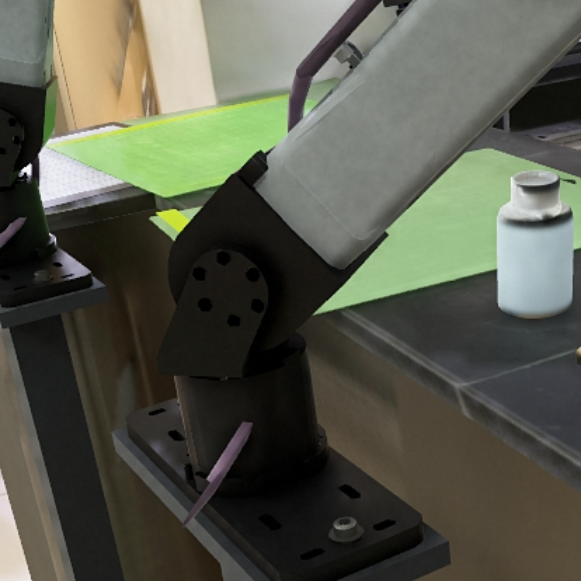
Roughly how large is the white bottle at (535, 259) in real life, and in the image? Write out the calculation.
Real size: about 9.5 cm
Endpoints: (535, 170), (535, 318)
Apparent size = 318 - 170 = 148 px
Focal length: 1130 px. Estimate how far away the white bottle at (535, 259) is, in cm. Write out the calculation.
Distance from the camera = focal length * real size / apparent size = 1130 * 9.5 / 148 = 72.5 cm
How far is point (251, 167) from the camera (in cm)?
44.5
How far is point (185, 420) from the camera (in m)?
0.517
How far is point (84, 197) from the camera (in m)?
1.128
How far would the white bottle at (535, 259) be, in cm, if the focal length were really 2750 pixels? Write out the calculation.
Distance from the camera = focal length * real size / apparent size = 2750 * 9.5 / 148 = 176.5 cm
